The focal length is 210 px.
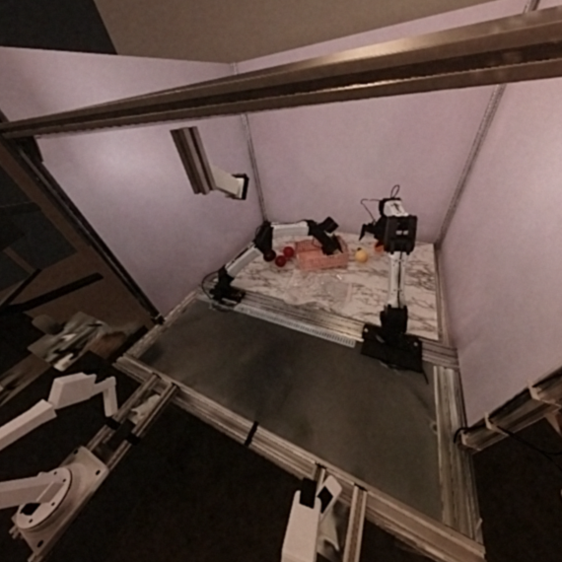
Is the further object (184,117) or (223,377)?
(223,377)

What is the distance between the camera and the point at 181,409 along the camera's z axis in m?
1.317

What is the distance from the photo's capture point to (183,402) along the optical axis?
77.8 cm

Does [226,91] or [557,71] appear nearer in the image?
[557,71]

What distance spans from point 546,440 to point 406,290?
112.4 centimetres

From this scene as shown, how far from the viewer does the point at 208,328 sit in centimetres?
99.6

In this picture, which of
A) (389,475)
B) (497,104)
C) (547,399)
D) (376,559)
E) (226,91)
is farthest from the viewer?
(376,559)

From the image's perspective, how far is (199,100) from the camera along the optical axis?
280mm

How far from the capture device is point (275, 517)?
41.51 inches

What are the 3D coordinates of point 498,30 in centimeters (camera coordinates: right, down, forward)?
(21.4, -24.6, 18.8)

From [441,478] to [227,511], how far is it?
108.0cm

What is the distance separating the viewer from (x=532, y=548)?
850mm

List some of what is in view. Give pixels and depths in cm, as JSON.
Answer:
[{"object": "pink plastic basket", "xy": [317, 255], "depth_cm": 127.3}, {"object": "clear plastic bag", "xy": [338, 295], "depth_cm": 101.8}]

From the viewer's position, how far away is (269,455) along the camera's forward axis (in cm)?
62.0

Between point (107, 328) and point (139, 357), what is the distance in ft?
0.907

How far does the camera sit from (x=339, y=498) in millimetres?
532

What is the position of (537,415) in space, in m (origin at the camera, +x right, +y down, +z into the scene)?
(0.453, 0.236, 0.356)

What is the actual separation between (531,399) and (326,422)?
1.560 feet
